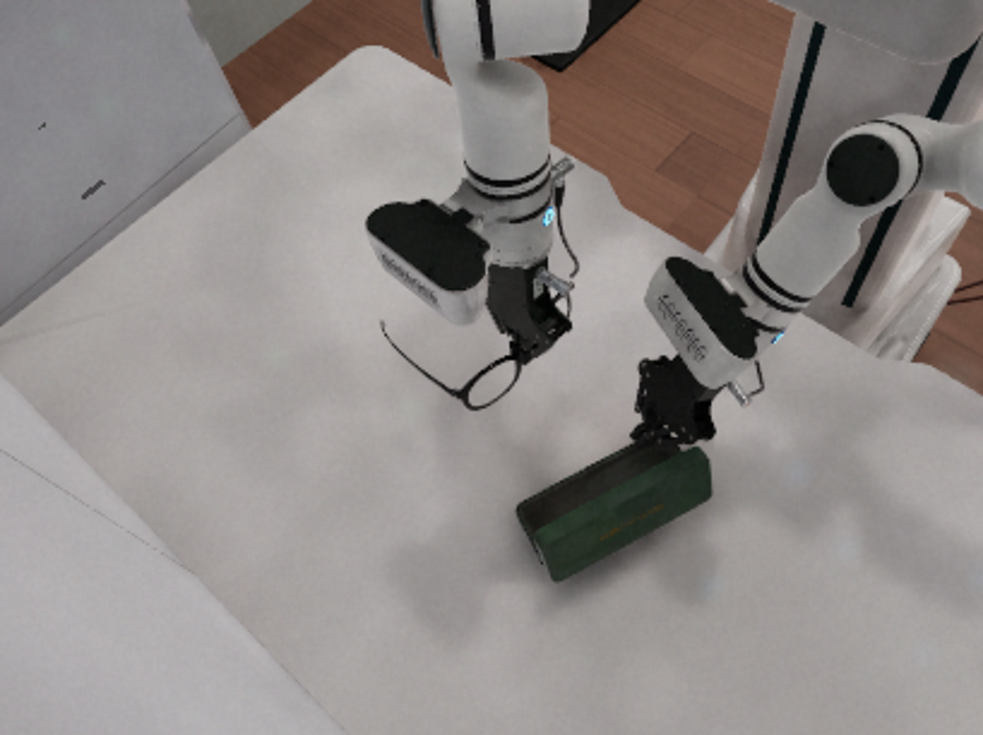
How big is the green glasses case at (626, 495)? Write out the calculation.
True size ≈ 16.2 cm
Endpoints: (531, 547), (704, 454)
Size in the image = √((704 - 531)² + (547 - 454)²) = 196 px
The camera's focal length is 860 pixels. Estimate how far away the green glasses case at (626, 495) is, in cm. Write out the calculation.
Distance = focal length · true size / size in the image = 860 · 16.2 / 196 = 71.1 cm
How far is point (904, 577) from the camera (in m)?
0.749
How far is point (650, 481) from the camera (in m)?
0.707
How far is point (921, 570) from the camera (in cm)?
75.1
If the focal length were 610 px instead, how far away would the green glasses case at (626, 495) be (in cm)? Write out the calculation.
Distance = focal length · true size / size in the image = 610 · 16.2 / 196 = 50.4 cm
